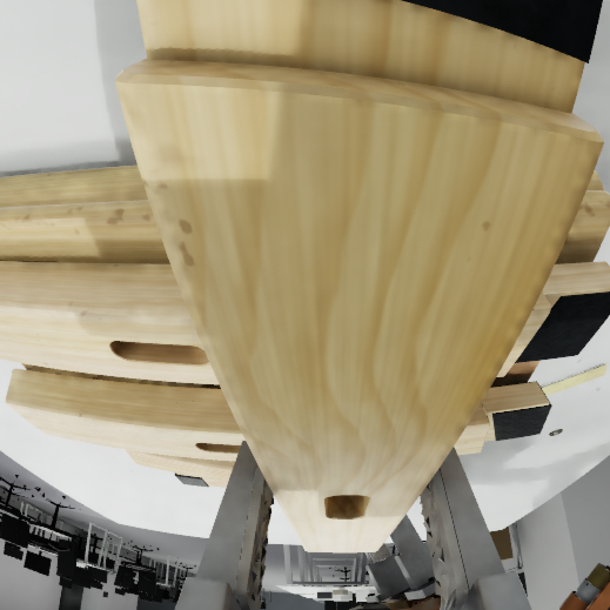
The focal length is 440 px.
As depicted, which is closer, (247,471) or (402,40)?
(402,40)

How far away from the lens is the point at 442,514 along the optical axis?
0.079 metres

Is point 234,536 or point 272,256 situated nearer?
point 272,256

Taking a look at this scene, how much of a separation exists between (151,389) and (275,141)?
0.556ft

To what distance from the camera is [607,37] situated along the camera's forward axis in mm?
84

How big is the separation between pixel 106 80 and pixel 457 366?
11.7 cm

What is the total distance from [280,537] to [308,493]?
24.94 inches

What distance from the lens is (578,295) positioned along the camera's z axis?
10.2cm

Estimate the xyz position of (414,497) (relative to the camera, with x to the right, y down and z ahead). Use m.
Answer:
(0.024, 0.046, 0.094)

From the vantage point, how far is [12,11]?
0.283 ft

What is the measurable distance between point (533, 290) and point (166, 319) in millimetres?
90

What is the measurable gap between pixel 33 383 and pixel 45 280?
9.2 cm

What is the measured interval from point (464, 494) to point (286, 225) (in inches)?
3.01

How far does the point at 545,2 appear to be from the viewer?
2.1 cm

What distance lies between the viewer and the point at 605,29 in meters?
0.083

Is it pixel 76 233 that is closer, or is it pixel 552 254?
pixel 552 254

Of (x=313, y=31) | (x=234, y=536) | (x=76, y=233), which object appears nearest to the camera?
(x=313, y=31)

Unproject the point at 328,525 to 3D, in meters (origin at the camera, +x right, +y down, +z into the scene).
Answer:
(0.006, 0.068, 0.124)

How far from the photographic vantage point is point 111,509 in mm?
603

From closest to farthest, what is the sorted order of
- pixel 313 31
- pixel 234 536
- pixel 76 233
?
pixel 313 31, pixel 234 536, pixel 76 233

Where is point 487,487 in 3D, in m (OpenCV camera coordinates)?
(0.180, 0.194, 0.403)

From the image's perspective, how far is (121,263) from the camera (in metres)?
0.121

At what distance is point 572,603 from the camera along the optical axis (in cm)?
42.6
